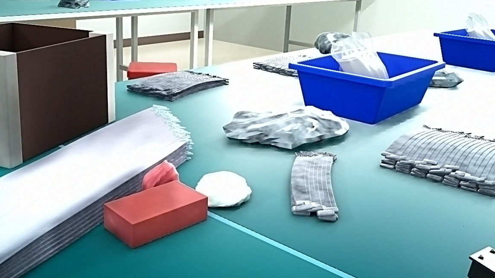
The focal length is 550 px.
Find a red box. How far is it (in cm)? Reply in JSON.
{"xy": [186, 202], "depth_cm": 73.0}
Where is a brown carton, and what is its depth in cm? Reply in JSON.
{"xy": [21, 119], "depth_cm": 90.5}
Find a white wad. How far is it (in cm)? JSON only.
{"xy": [218, 189], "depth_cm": 79.5}
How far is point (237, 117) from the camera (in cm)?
111.3
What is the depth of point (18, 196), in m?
0.71
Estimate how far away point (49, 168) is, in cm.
80.2
